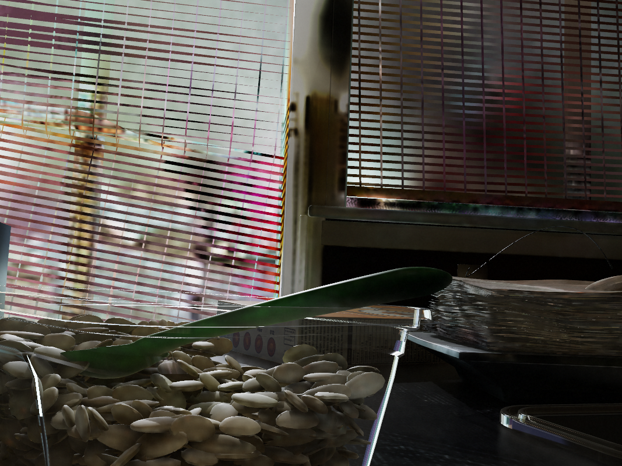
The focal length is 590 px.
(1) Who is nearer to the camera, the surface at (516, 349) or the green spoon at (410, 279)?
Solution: The green spoon at (410, 279).
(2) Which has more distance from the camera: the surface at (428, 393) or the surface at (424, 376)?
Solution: The surface at (424, 376).
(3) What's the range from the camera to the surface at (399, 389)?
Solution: About 18.1 inches.
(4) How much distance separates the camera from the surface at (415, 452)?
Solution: About 11.0 inches.
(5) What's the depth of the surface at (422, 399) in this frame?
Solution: About 16.6 inches.
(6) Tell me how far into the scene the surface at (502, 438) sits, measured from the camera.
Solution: About 12.4 inches.
